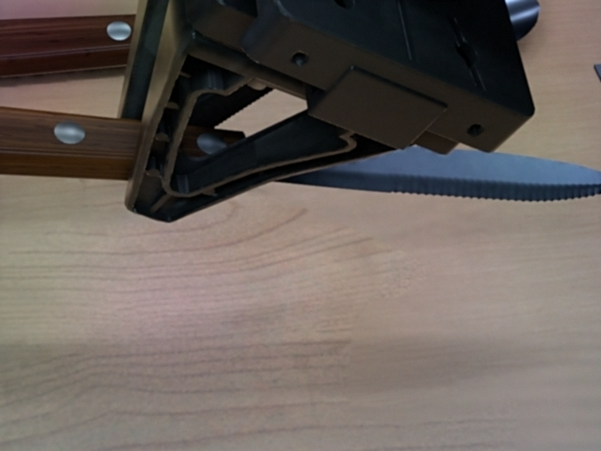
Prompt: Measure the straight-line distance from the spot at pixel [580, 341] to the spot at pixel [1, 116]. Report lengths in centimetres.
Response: Around 18.2 cm

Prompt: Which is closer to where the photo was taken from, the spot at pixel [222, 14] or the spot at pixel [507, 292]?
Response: The spot at pixel [222, 14]

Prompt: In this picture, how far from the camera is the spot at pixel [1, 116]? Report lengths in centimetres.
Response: Around 37.2 cm

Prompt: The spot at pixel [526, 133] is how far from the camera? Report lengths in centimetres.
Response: Around 49.5 cm

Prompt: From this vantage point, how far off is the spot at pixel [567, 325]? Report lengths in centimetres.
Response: Around 45.6 cm

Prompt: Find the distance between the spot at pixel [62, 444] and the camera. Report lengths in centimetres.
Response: Around 41.3 cm

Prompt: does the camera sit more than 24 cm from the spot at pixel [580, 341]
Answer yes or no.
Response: Yes

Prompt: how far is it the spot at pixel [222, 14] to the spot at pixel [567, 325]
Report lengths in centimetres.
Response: Around 18.6 cm

